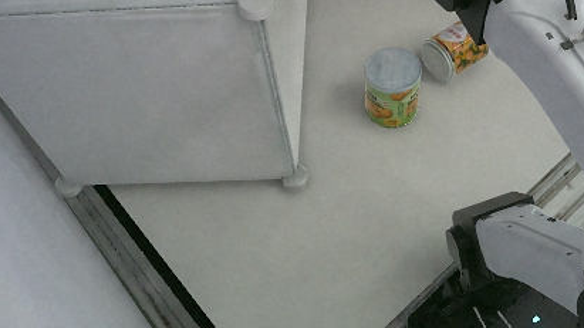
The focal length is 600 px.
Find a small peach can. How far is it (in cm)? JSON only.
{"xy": [401, 104], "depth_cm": 80.3}
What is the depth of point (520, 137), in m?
0.82
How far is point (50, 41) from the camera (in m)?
0.59
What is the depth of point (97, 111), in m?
0.68
